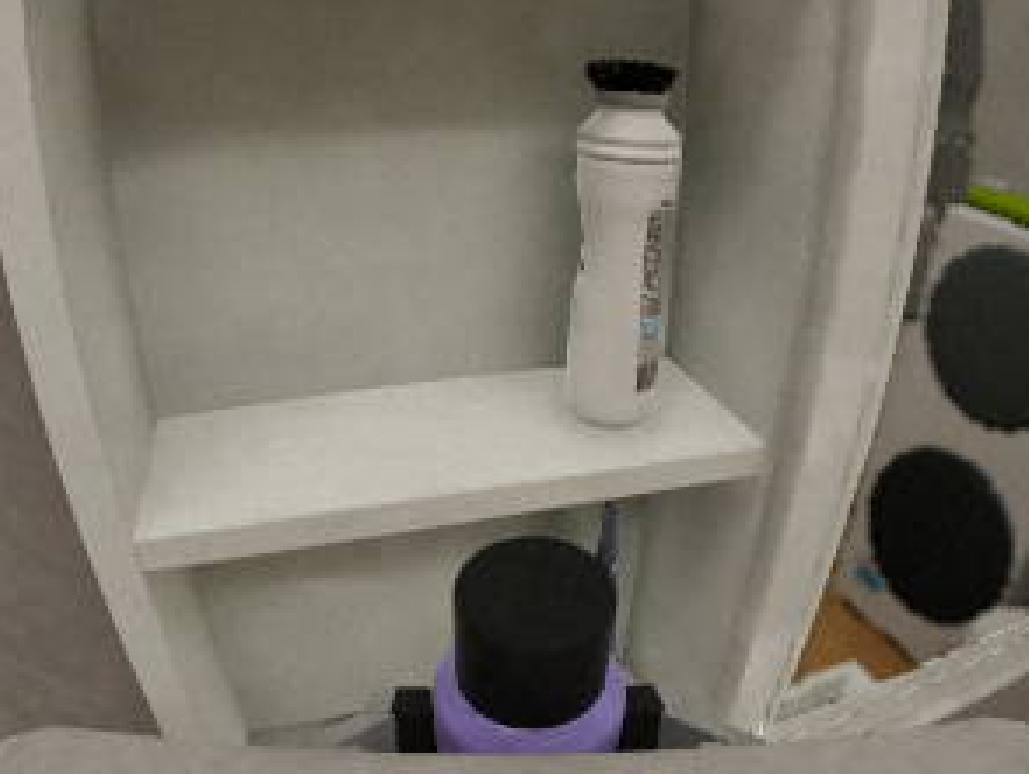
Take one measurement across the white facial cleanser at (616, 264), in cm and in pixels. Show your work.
Actual span ≈ 3.1 cm
Edge pixels: (581, 263), (661, 267)
Span in pixels = sqrt((661 - 581)^2 + (267 - 263)^2) = 80 px
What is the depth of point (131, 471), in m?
0.259
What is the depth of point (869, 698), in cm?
43.3
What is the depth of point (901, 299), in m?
0.267
